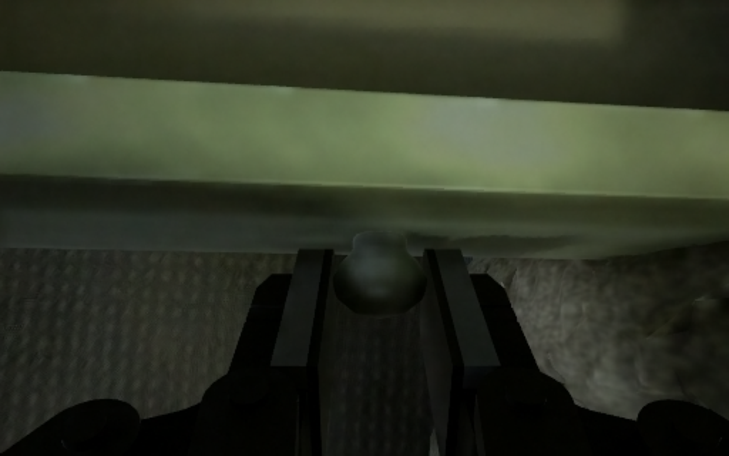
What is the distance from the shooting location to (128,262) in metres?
0.69

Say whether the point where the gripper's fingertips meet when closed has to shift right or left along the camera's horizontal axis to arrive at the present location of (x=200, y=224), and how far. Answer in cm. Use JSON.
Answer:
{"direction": "left", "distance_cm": 3.2}

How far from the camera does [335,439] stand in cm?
68.8

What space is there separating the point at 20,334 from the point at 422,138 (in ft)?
2.41

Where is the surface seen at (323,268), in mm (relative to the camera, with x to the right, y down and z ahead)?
(-7, 7, 102)

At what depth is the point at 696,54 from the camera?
16.1 cm

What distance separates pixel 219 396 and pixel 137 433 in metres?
0.01

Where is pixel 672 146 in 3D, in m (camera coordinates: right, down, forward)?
(0.041, -0.011, 0.076)

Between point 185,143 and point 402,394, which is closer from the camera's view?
point 185,143

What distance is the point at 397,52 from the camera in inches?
5.91

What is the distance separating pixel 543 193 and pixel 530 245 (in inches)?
2.19

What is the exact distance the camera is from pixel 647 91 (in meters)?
0.16

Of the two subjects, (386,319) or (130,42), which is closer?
(130,42)

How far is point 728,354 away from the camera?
4.42 inches

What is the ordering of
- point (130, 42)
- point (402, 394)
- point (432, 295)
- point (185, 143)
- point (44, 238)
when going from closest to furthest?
point (185, 143) < point (432, 295) < point (44, 238) < point (130, 42) < point (402, 394)

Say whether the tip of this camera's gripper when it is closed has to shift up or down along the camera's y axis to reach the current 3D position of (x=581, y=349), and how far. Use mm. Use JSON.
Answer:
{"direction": "down", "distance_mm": 19}

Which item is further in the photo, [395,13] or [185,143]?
[395,13]

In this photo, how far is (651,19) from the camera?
161 millimetres

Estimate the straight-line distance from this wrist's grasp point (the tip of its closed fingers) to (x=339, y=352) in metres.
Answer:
0.61

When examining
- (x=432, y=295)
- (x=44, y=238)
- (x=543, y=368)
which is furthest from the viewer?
(x=543, y=368)

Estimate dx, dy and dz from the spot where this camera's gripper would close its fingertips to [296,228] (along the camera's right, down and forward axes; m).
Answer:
(-0.015, -0.015, -0.006)

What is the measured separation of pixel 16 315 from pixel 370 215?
71.6 centimetres

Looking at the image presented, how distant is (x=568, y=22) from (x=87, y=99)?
0.439ft

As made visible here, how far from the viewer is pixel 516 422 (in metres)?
0.07

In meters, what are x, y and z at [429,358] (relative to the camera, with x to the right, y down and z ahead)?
(0.012, 0.024, 0.104)

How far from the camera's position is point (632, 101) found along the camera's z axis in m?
0.16
